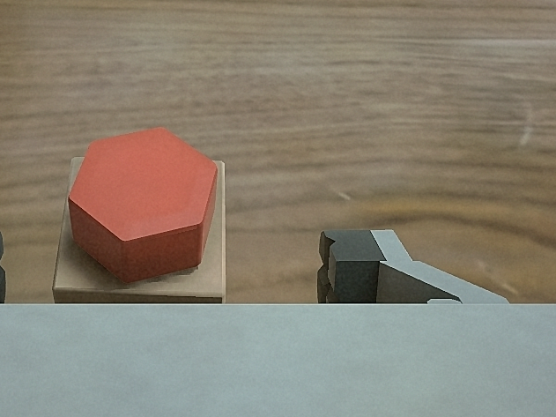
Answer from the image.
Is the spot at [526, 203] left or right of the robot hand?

right

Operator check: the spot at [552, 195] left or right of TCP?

right

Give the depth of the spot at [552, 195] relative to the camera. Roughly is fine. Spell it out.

twenty-three centimetres

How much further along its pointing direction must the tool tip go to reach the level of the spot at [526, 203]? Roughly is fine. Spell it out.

five centimetres

